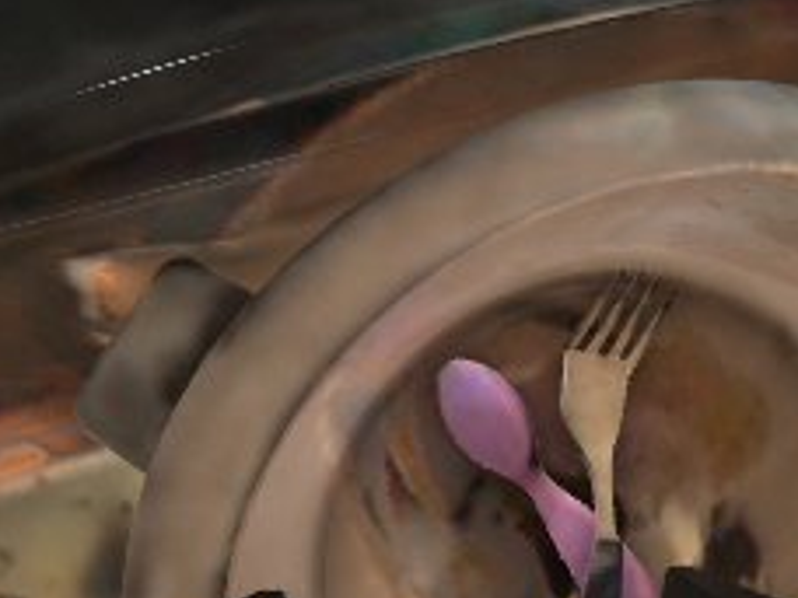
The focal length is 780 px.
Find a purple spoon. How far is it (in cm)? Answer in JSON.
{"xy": [477, 403], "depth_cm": 24.2}
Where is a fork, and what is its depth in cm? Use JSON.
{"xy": [600, 596], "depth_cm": 21.6}
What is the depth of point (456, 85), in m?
0.140
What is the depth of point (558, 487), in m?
0.236
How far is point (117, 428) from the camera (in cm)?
12.8
